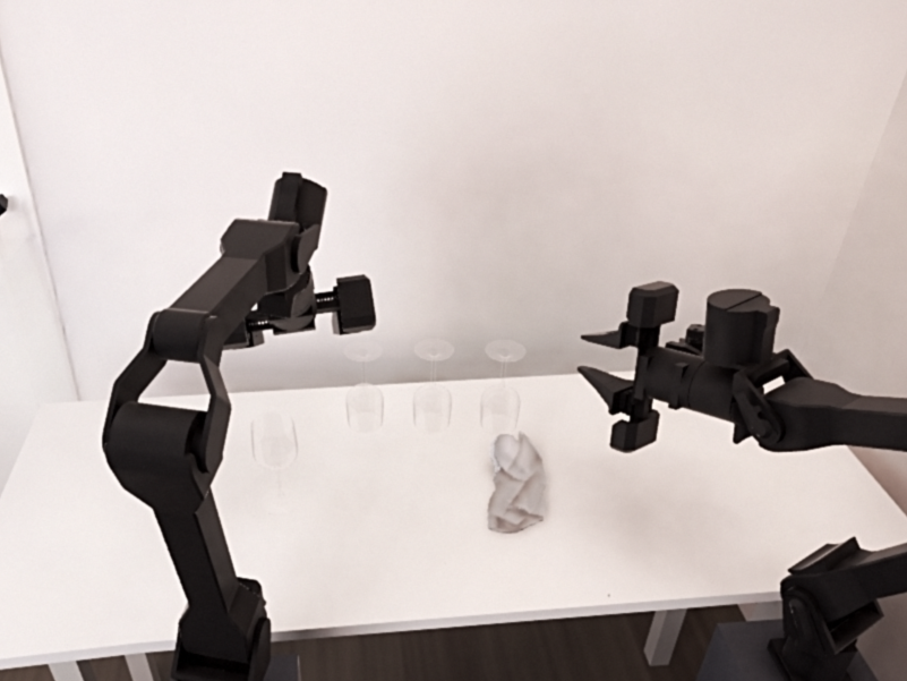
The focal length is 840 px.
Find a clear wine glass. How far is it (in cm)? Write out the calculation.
Pixel: (364, 418)
Opposite edges: (363, 340), (365, 432)
Size in pixels = sqrt((365 - 363)^2 + (432 - 340)^2) = 92 px
Physical size ≈ 13.7 cm
Distance from the camera = focal length * physical size / size in pixels = 840 * 13.7 / 92 = 125.1 cm
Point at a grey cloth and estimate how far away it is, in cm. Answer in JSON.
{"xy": [523, 498], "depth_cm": 111.3}
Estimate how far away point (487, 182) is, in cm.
133.9
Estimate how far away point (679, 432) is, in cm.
123.2
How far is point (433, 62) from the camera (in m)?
1.22
